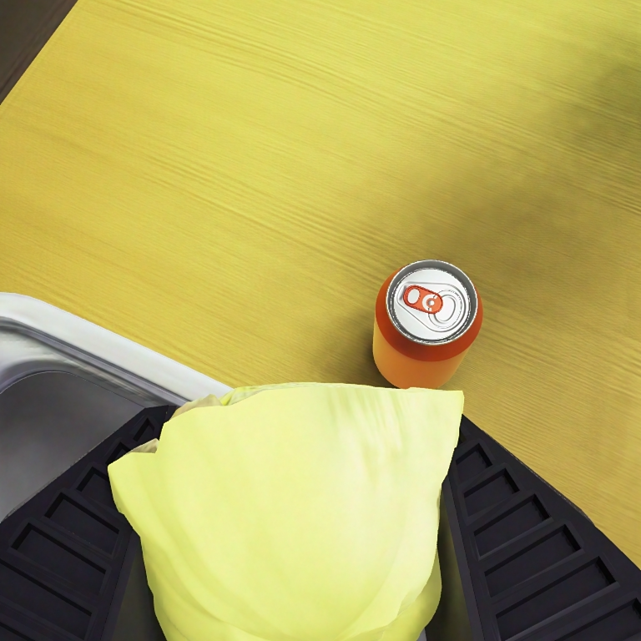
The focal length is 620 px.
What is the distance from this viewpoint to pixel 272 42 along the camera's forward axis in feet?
1.905

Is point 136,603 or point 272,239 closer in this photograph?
point 136,603

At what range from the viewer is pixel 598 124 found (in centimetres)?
53.1

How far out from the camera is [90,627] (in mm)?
61

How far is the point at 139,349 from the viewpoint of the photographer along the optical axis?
18.4 cm

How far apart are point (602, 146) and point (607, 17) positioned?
0.452 ft

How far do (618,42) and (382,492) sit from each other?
24.21 inches

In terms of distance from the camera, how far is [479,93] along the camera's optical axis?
54.9cm

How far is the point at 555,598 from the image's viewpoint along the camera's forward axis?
6.5cm

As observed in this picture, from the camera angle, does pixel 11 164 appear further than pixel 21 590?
Yes

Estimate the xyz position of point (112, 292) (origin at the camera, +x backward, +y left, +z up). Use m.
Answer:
(-0.511, 0.171, 0.023)

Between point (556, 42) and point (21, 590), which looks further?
point (556, 42)

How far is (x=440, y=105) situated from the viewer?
547 mm

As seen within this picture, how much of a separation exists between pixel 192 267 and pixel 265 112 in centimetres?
16.0

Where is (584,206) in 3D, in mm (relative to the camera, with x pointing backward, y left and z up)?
(-508, -216, 93)

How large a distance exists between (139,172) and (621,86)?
1.404 feet

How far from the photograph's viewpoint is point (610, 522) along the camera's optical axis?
0.432 meters
